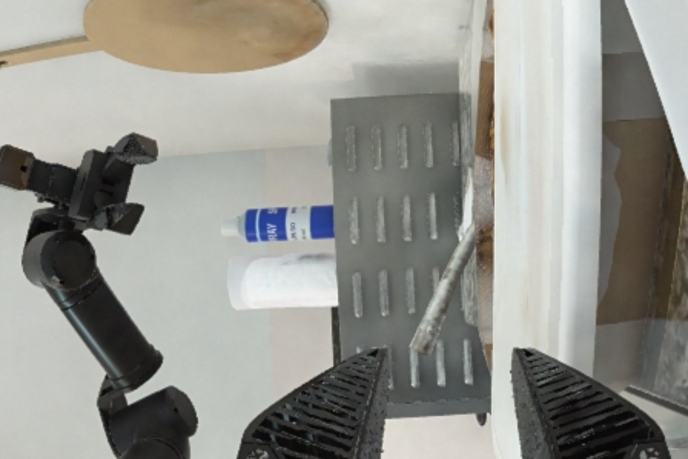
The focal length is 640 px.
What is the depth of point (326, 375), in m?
0.15
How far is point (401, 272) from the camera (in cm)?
114.3
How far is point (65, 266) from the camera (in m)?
0.69
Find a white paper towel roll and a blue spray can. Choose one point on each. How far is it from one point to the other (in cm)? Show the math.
White paper towel roll: pixel (254, 292), depth ≈ 115.7 cm
Blue spray can: pixel (255, 226), depth ≈ 115.5 cm
Difference in the image plane ≈ 12.3 cm
Depth difference = 115.7 - 115.5 = 0.2 cm
Straight-line distance = sqrt(difference in the image plane^2 + depth difference^2) = sqrt(12.3^2 + 0.2^2) = 12.3 cm
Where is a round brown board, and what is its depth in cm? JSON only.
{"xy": [263, 29], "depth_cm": 95.5}
